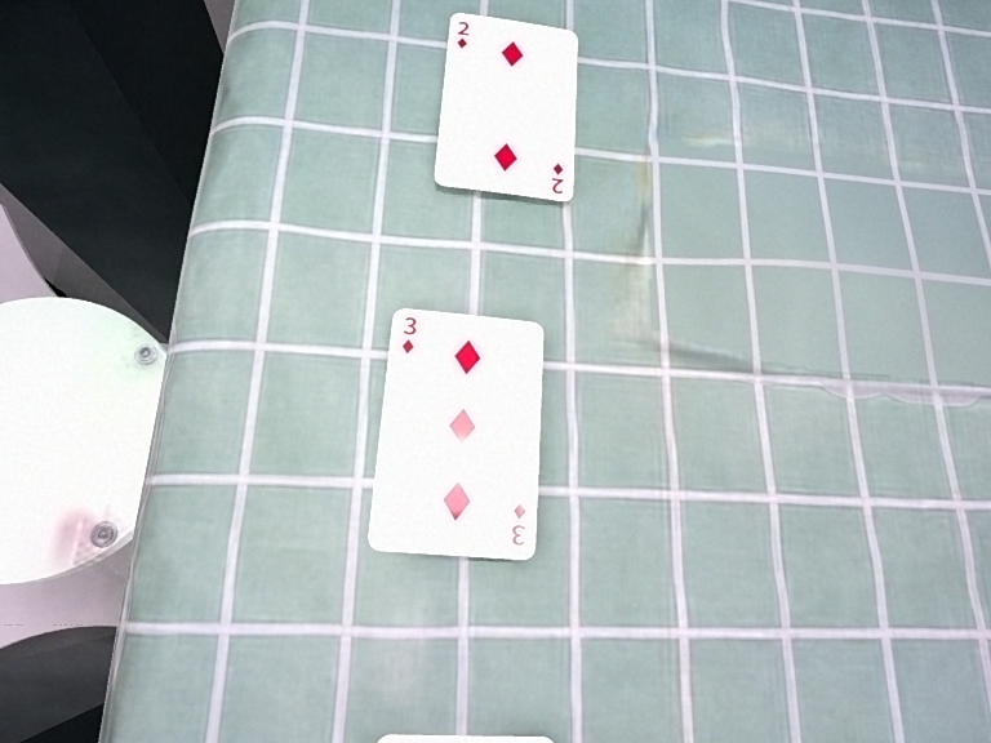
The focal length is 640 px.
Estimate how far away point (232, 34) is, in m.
0.278
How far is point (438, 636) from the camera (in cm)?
21.1
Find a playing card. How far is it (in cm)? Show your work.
Pixel: (507, 148)
Edges: (442, 100), (575, 113)
Apparent span = sqrt((575 - 442)**2 + (113 - 100)**2) = 134 px
True span ~ 5.6 cm
Depth = focal length * true span / apparent span = 640 * 5.6 / 134 = 26.7 cm
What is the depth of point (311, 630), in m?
0.206
